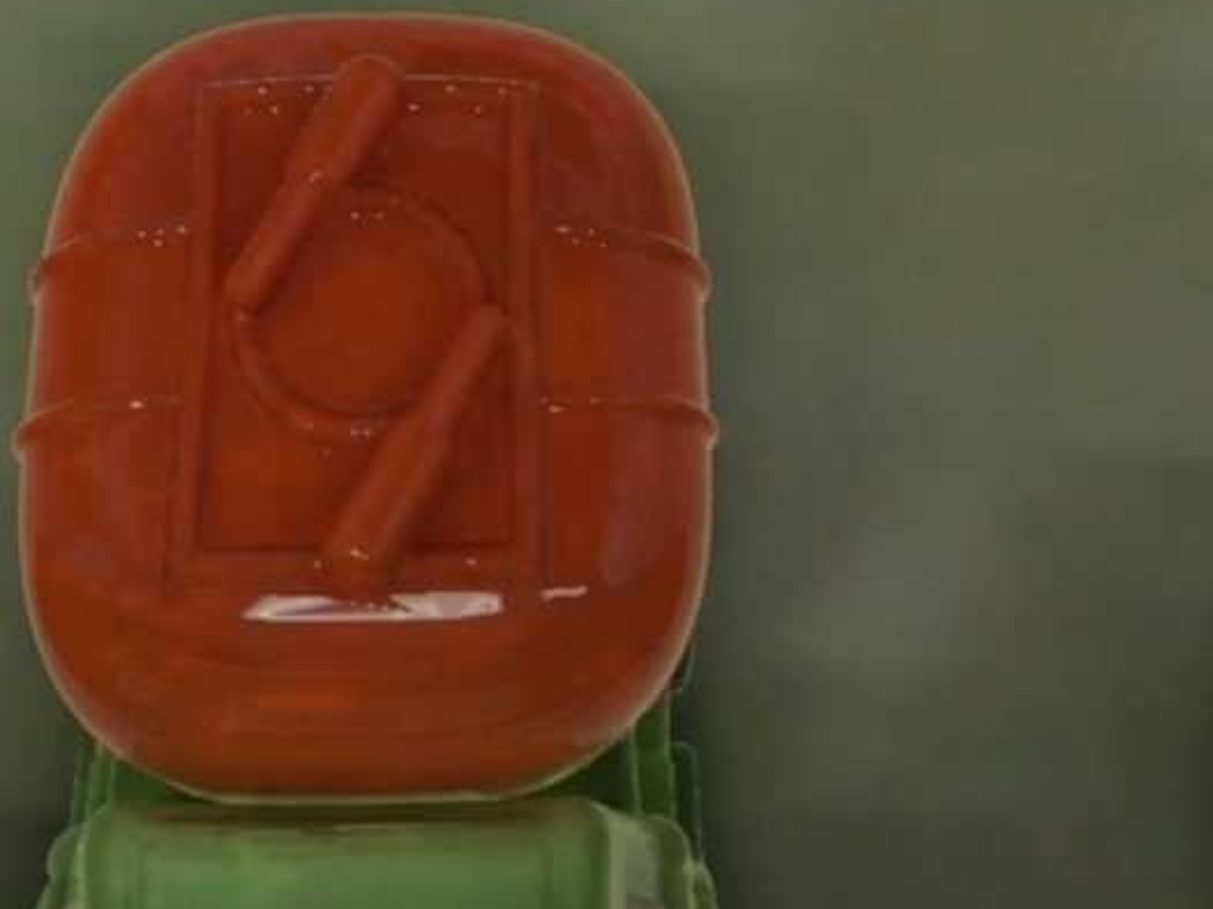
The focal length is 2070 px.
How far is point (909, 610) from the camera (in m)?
0.105
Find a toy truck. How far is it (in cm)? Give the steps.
Position in the image: (455, 467)
Edges: (21, 545), (707, 545)
Span in pixels = 707 - 21 = 686 px
True span: about 2.4 cm
Depth = focal length * true span / span in pixels = 2070 * 2.4 / 686 = 7.2 cm
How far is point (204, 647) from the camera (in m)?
0.069
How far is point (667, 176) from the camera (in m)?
0.078
